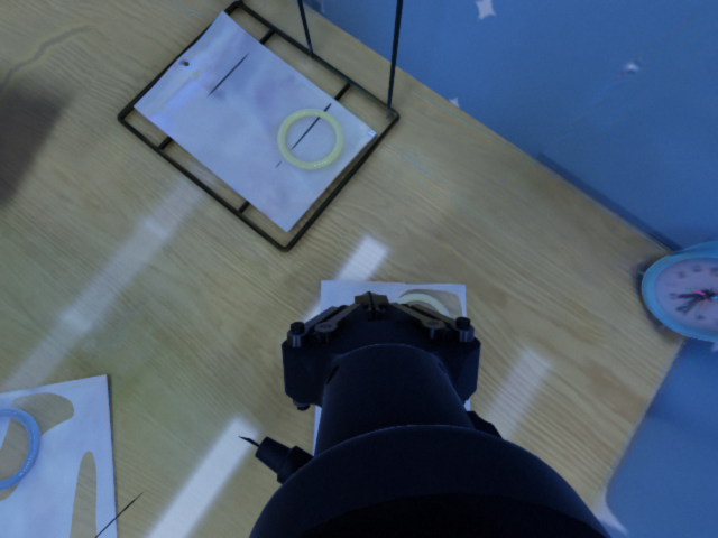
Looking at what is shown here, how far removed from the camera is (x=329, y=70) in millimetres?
319

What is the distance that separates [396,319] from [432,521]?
0.375 ft

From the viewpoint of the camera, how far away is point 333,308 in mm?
148

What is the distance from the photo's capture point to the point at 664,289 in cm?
27.2

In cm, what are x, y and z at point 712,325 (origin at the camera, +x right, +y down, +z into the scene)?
(33.7, 5.4, 24.7)

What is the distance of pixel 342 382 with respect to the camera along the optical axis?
0.270ft

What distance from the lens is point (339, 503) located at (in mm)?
36

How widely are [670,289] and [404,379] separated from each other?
0.36m

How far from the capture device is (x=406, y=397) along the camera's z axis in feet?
0.22

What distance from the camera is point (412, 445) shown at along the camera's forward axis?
0.04m

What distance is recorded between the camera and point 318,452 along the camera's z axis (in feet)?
0.22

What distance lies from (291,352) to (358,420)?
0.192 ft

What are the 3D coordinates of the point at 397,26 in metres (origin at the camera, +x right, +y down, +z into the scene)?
(0.031, -0.197, 0.211)

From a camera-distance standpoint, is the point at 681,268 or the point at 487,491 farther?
the point at 681,268

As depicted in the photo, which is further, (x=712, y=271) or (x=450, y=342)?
(x=712, y=271)

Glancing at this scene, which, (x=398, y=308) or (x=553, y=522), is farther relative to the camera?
(x=398, y=308)

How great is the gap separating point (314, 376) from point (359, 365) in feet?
0.10
